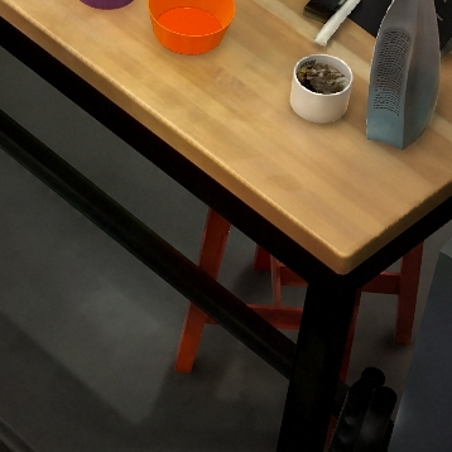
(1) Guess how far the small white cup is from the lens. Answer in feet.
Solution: Approx. 11.4 ft.
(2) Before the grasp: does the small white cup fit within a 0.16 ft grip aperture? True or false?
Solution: False.
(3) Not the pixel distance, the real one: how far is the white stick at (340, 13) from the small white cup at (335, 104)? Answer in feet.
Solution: Approx. 0.7 ft.
